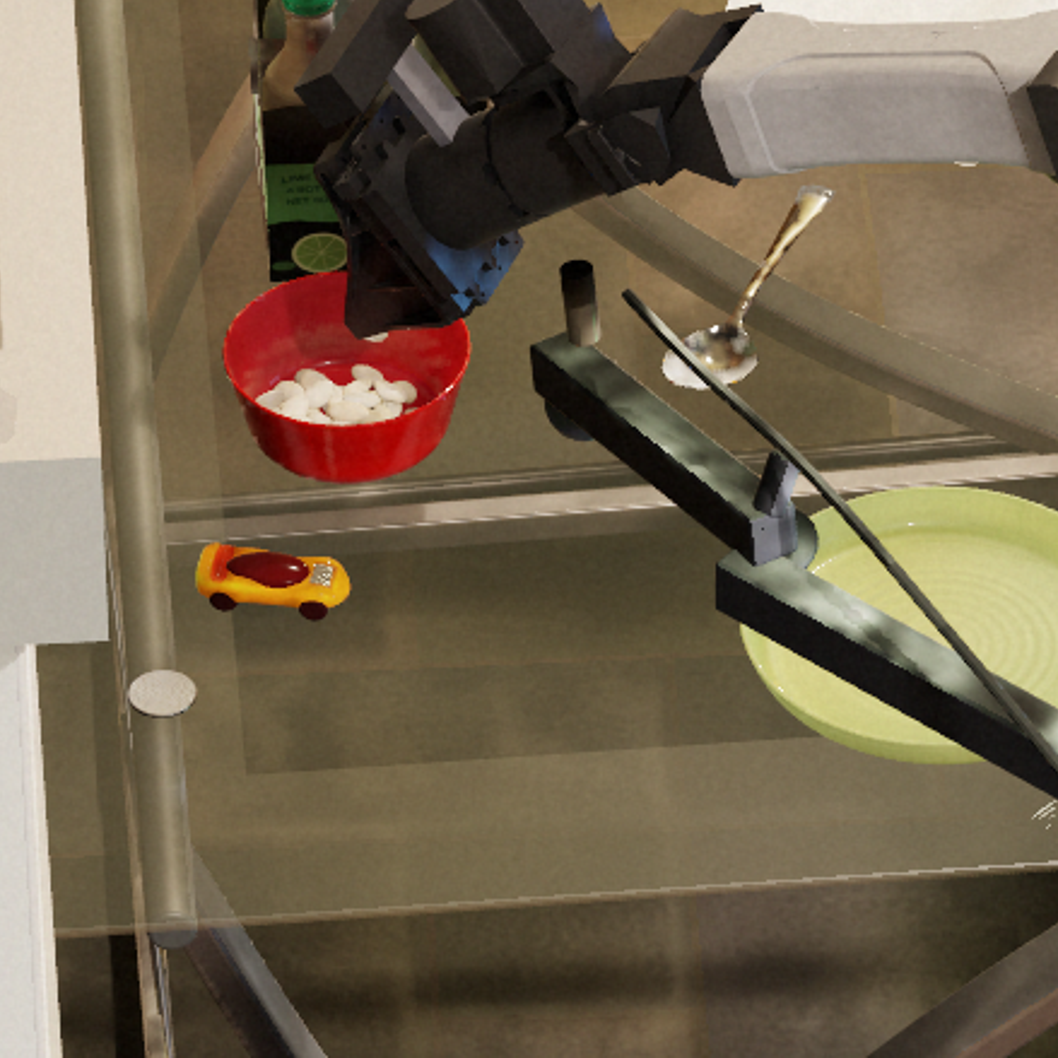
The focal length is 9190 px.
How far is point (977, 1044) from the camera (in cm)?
425.0
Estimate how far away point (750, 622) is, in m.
3.709
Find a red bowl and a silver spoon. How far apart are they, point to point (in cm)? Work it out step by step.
Red bowl: pixel (251, 341), depth ≈ 441.1 cm
Silver spoon: pixel (736, 345), depth ≈ 444.6 cm
Gap in the image plane ≈ 23.3 cm
Depth gap = 444.6 − 441.1 = 3.5 cm
Straight-line distance = √(gap in the image plane² + depth gap²) = √(23.3² + 3.5²) = 23.6 cm
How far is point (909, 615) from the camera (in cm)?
428.9
